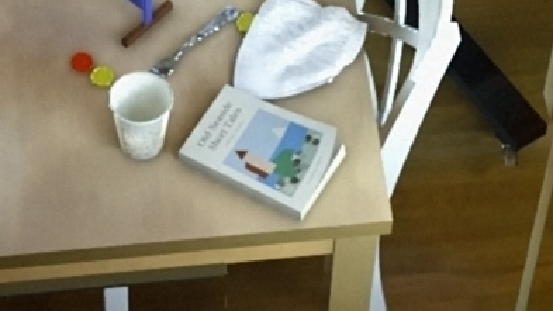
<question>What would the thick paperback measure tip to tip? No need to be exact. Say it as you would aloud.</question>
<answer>twenty centimetres</answer>
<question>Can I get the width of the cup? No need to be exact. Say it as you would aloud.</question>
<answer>eight centimetres</answer>
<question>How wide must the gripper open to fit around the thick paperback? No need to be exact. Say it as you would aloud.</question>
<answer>fourteen centimetres</answer>
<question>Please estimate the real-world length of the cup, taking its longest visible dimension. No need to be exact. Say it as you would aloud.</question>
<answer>thirteen centimetres</answer>
